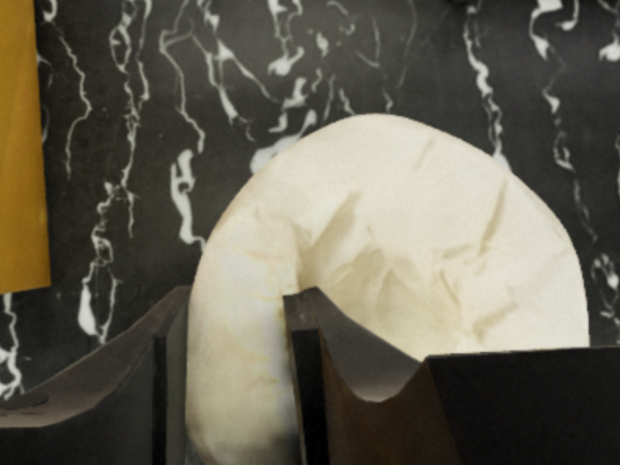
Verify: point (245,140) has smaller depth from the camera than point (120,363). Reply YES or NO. NO
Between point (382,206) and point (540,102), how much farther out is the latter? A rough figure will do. 17 cm
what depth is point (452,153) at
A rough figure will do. 15 cm
